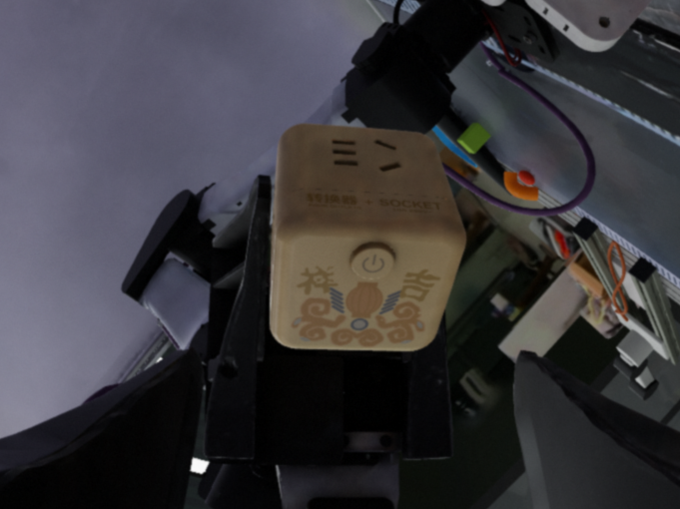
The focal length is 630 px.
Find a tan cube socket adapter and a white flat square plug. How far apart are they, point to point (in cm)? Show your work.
Tan cube socket adapter: pixel (332, 246), depth ≈ 17.8 cm
White flat square plug: pixel (585, 9), depth ≈ 26.4 cm
Offset across the image ≈ 16.0 cm
Depth offset = 26.4 - 17.8 = 8.6 cm
Distance = √(offset across the image² + depth offset²) = √(16.0² + 8.6²) = 18.2 cm
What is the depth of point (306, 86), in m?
0.864
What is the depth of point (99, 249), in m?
0.823
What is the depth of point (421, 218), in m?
0.180
